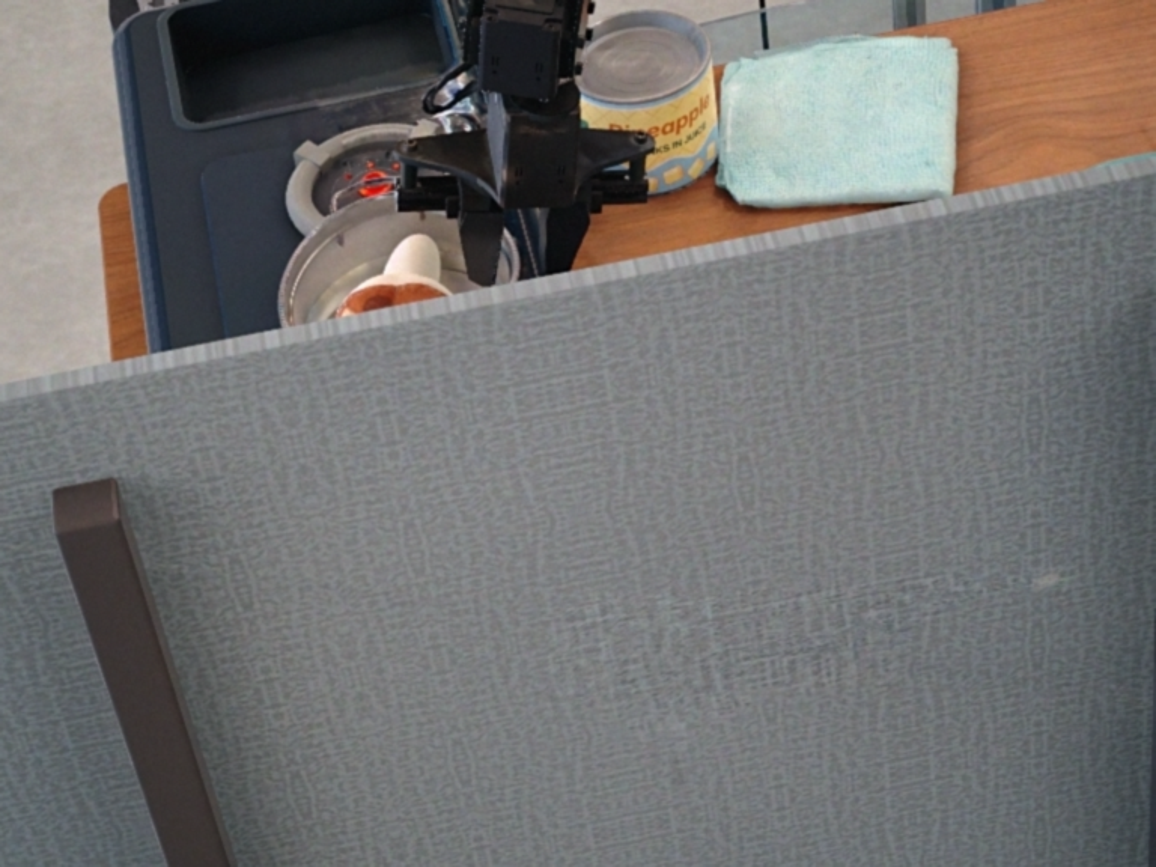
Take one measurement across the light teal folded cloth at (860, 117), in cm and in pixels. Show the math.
Actual size ≈ 10.8 cm
Edge pixels: (719, 125), (956, 112)
Apparent size = √((956 - 719)² + (125 - 112)²) = 237 px
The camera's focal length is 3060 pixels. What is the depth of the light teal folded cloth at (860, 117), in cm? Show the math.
Depth = focal length · actual size / apparent size = 3060 · 10.8 / 237 = 139.4 cm
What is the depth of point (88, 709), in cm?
106.3
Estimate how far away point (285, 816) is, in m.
1.119
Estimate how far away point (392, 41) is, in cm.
146.2
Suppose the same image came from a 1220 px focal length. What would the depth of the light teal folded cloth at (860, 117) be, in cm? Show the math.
Depth = focal length · actual size / apparent size = 1220 · 10.8 / 237 = 55.6 cm
